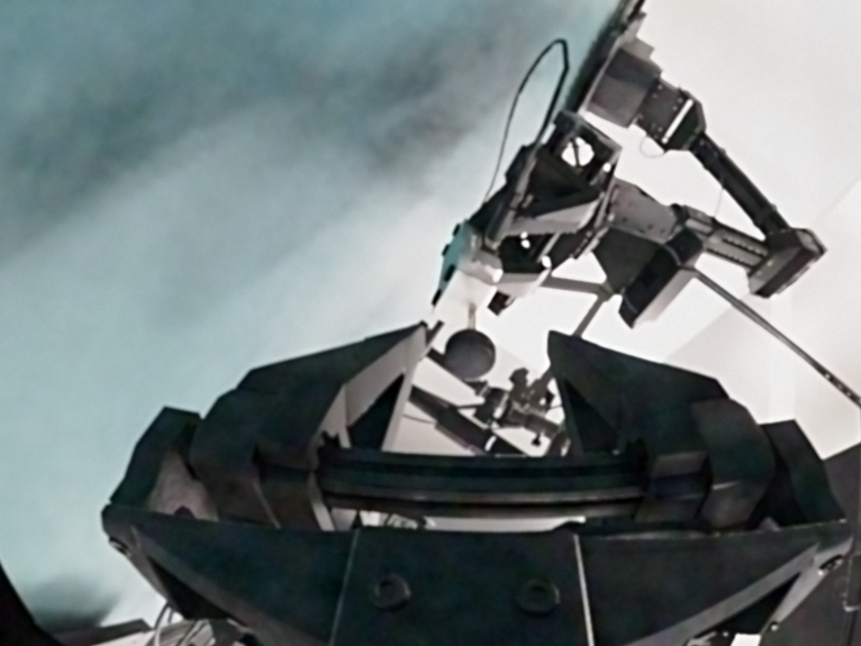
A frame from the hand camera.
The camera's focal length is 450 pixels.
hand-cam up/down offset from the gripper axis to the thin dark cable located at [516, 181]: 40 mm up
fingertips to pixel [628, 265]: 207 mm
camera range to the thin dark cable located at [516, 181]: 206 mm
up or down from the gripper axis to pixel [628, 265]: down
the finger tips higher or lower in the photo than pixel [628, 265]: lower
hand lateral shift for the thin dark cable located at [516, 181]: 14 mm right
